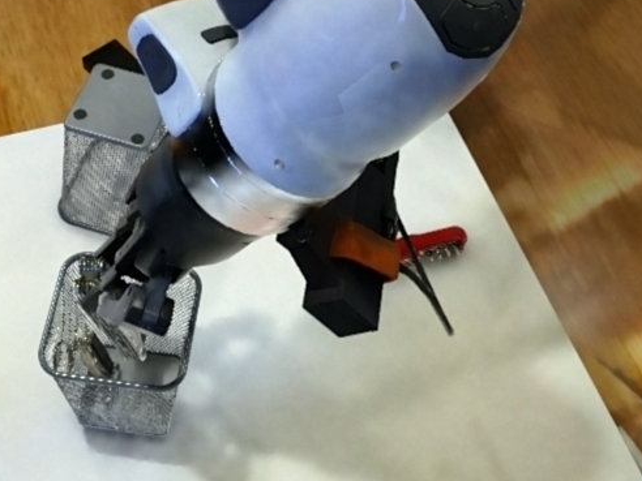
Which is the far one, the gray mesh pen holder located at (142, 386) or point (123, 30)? Point (123, 30).
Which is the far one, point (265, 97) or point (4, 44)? Point (4, 44).
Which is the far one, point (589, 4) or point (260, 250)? Point (589, 4).
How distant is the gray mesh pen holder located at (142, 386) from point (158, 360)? 132 mm.
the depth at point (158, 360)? 816 mm.
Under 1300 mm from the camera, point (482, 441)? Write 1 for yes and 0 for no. 1
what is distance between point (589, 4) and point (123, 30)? 880 mm.
